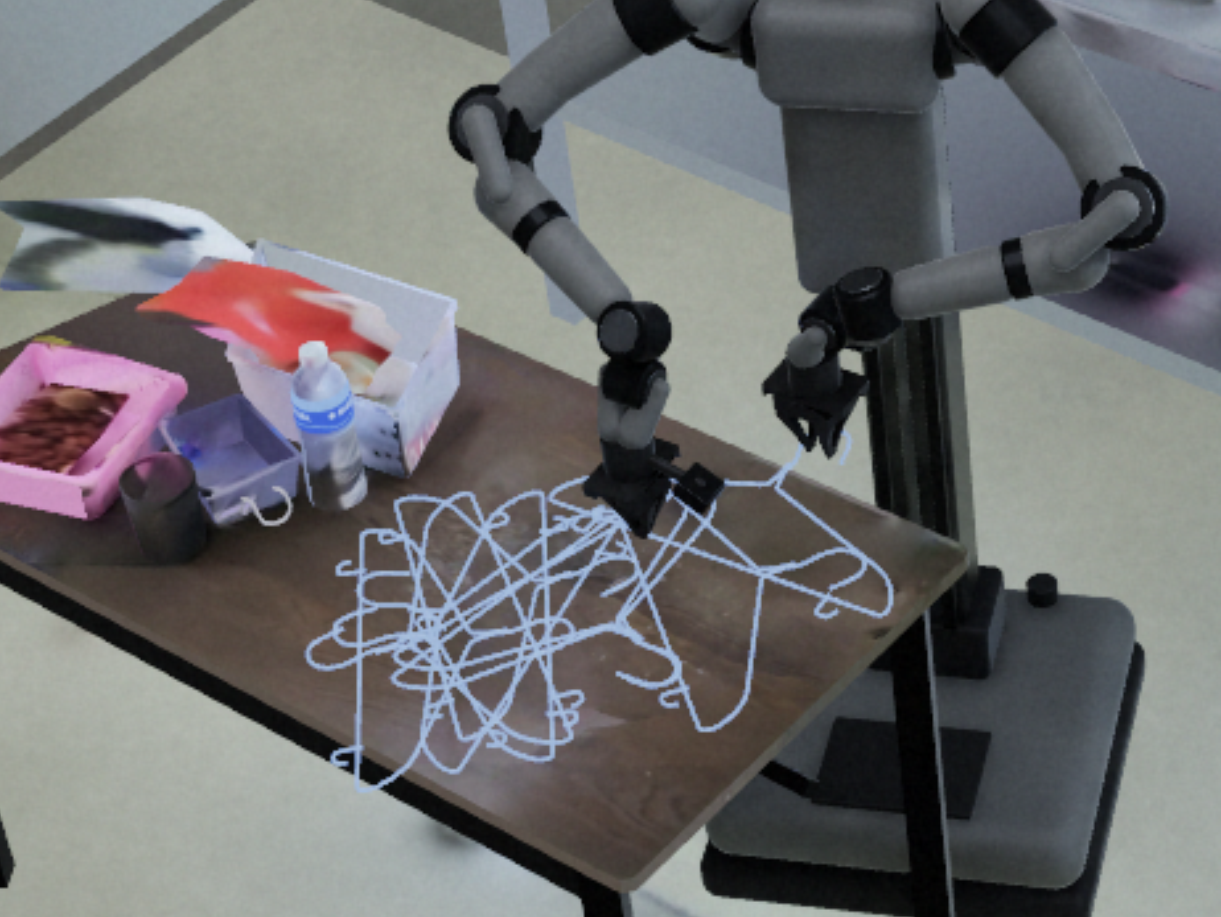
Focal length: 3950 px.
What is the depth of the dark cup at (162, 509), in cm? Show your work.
Real span ≈ 12.6 cm
Edge pixels: (152, 454), (173, 562)
Span in the image = √((173 - 152)² + (562 - 454)²) = 110 px
Depth = focal length · real span / span in the image = 3950 · 12.6 / 110 = 452.5 cm
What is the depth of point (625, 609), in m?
4.32
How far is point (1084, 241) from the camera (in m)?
4.05
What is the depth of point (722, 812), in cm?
488.7
